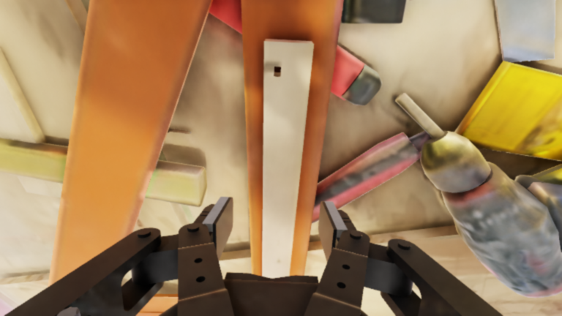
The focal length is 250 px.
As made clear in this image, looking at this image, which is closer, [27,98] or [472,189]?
[472,189]

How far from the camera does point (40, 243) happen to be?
1.113ft

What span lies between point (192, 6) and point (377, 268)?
0.174m

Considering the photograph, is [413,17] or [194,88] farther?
[194,88]

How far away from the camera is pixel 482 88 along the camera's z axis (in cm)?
18.5

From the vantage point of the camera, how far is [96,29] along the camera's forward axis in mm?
158

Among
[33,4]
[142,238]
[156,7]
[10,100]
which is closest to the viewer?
[142,238]

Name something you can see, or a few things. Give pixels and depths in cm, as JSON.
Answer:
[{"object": "pale wooden strip", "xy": [283, 149], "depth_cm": 19.0}]

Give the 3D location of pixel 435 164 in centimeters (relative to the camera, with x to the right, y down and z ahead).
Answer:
(11.7, 0.5, 18.7)

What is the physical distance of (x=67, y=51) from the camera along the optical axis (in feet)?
0.628

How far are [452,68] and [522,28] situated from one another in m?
0.041

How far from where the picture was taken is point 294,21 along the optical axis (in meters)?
0.155

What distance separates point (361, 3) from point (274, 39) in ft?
0.193

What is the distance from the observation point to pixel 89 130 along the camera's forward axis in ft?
0.644

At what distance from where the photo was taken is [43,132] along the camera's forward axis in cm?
23.6

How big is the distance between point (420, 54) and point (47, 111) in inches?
12.44

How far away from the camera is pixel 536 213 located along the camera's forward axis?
174 millimetres

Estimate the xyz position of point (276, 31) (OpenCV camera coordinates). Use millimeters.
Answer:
(-3, -81, 158)
